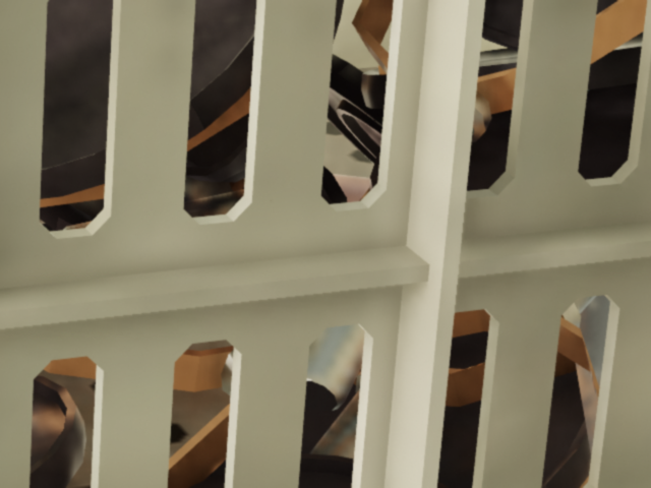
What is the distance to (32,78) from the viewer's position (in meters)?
0.27

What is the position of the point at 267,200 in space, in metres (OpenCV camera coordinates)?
(-0.006, -0.005, 0.285)

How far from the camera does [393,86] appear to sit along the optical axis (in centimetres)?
28.7

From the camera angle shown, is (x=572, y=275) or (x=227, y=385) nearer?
(x=572, y=275)

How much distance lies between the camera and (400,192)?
292 mm

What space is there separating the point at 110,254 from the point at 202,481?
12.1 centimetres

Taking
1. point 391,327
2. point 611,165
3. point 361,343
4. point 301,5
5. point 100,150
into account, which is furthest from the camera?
point 611,165

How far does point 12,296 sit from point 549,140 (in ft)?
0.21

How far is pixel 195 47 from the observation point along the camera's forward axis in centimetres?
43.4

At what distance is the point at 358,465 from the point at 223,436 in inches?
3.67

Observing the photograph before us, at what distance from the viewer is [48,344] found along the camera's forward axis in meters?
0.28

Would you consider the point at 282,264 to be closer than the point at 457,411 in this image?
Yes

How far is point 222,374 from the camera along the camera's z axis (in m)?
0.46

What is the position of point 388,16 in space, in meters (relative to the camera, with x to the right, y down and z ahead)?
(0.011, -0.040, 0.459)

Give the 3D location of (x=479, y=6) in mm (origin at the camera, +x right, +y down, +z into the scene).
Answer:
(16, -25, 277)

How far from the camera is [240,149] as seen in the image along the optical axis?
456 mm

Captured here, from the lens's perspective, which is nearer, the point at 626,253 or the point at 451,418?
the point at 626,253

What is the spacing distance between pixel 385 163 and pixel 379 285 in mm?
14

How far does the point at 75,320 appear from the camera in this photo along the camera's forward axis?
274 mm

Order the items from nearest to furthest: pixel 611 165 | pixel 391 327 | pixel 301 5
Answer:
pixel 301 5 < pixel 391 327 < pixel 611 165

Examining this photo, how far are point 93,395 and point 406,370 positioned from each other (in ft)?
0.61

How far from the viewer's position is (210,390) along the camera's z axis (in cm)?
48.0
